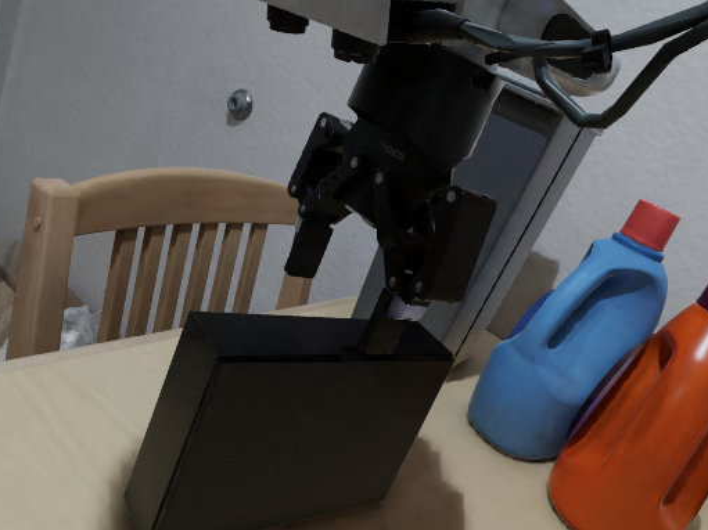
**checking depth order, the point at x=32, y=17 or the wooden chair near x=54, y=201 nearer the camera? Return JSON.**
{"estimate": "wooden chair near x=54, y=201"}

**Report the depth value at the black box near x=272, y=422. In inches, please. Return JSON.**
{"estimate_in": 14.3}

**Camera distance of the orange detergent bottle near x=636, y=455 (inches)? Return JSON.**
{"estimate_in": 19.9}

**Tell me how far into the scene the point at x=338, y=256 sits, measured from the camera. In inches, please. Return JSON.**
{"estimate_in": 45.3}

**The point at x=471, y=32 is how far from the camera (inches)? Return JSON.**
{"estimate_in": 7.3}

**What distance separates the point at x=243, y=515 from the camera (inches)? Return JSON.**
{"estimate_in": 15.4}

